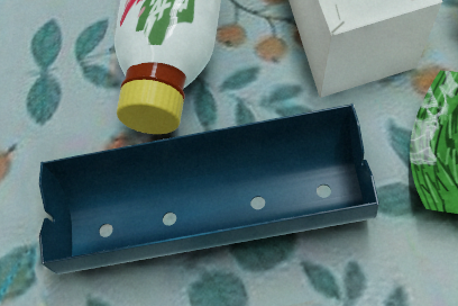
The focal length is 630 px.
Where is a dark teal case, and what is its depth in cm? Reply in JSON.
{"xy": [136, 203], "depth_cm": 36.3}
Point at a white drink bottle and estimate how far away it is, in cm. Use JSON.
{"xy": [173, 35], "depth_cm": 34.5}
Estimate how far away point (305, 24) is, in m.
0.374
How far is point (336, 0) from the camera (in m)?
0.337
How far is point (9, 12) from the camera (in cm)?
44.0
